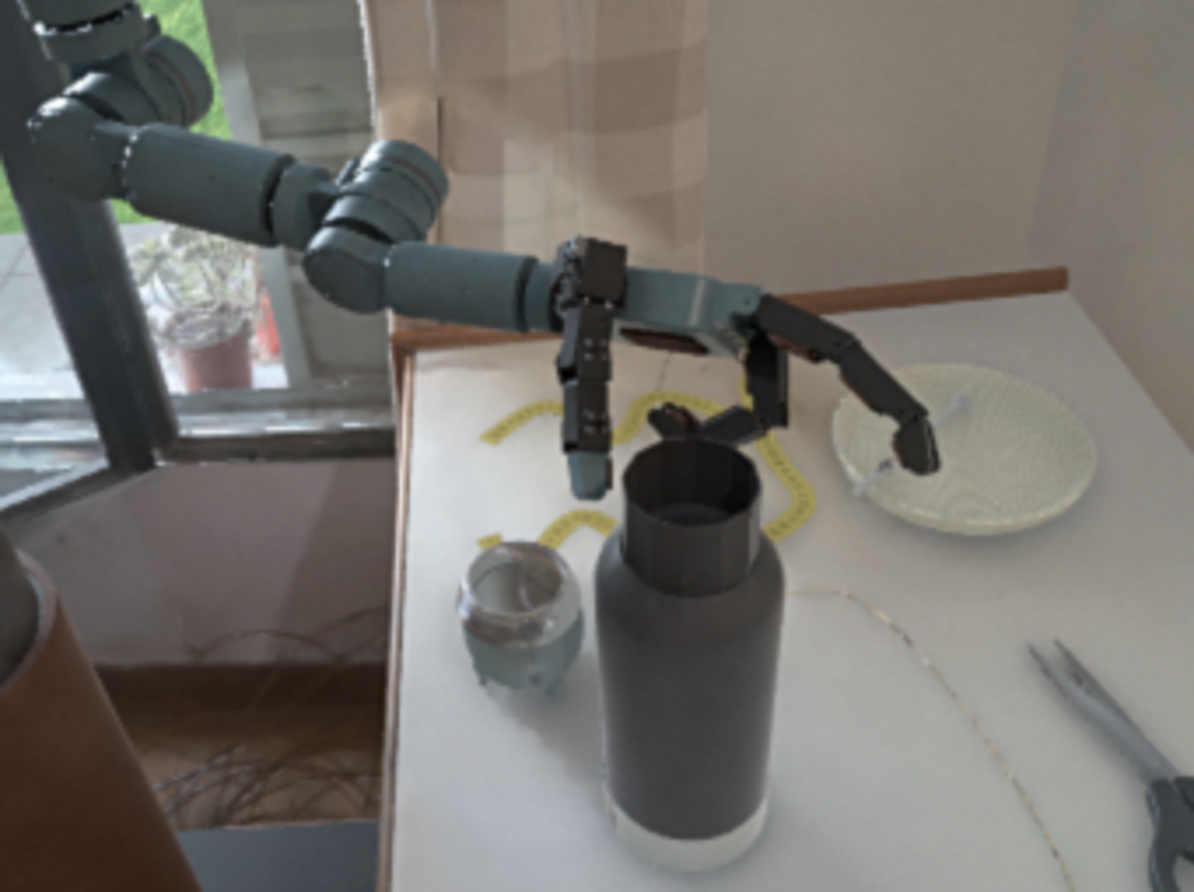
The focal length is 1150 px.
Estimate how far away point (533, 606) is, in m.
0.738
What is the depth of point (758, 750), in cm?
60.2
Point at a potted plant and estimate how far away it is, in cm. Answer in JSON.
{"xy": [211, 327], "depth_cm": 138.6}
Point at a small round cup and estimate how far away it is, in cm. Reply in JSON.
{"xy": [502, 589], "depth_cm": 75.2}
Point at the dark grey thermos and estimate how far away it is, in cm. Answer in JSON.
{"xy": [674, 781], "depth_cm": 59.9}
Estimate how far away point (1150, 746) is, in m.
0.676
